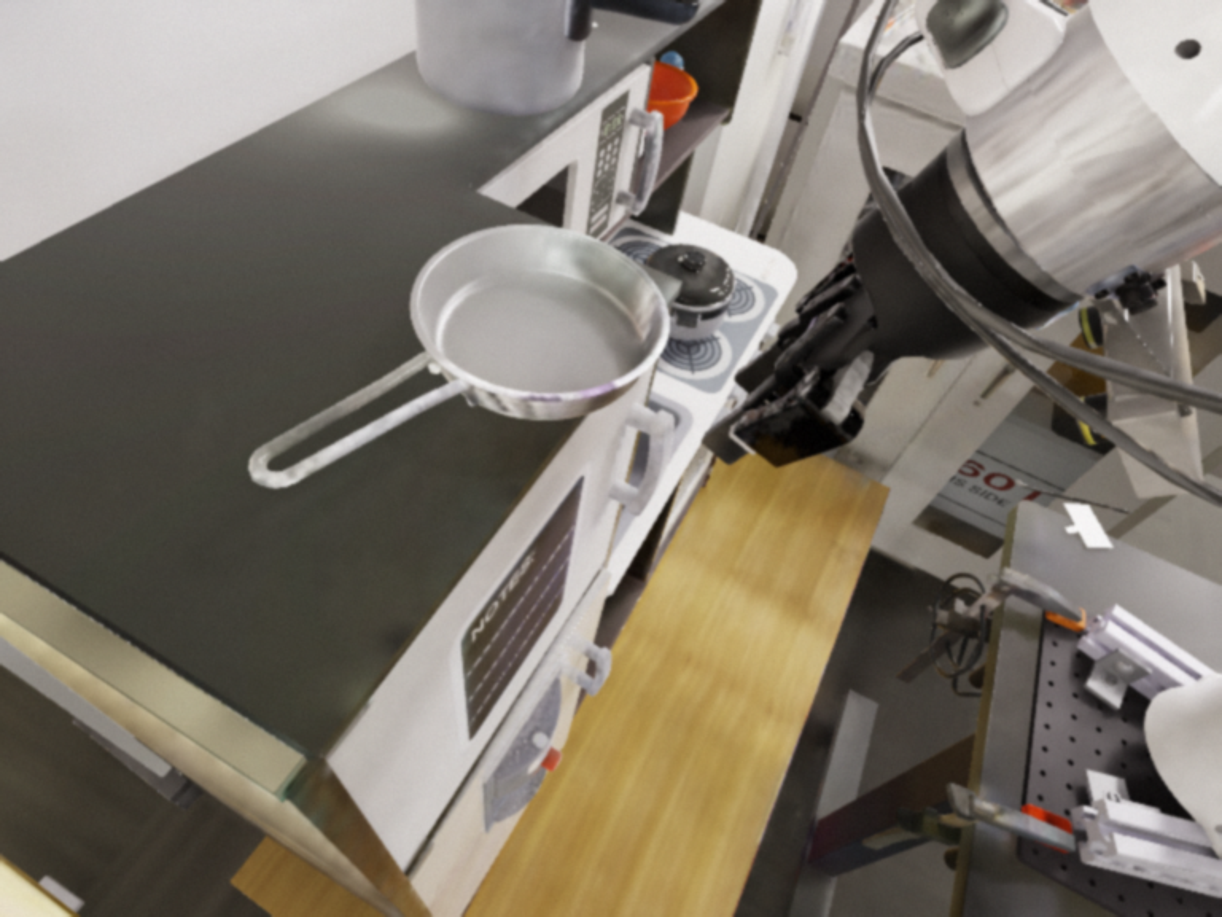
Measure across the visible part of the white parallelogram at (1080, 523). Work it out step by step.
Physical span ≈ 6.5 cm
Endpoints: (1068, 503), (1094, 547)
Span in pixels = √((1094 − 1068)² + (547 − 503)²) = 51 px
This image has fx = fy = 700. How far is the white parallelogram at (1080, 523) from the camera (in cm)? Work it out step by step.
Depth = focal length × physical span / span in pixels = 700 × 6.5 / 51 = 89.2 cm
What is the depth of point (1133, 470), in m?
0.247
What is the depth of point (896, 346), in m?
0.278
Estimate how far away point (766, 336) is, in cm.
104.1
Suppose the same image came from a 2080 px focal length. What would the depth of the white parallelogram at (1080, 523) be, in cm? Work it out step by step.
Depth = focal length × physical span / span in pixels = 2080 × 6.5 / 51 = 265.1 cm
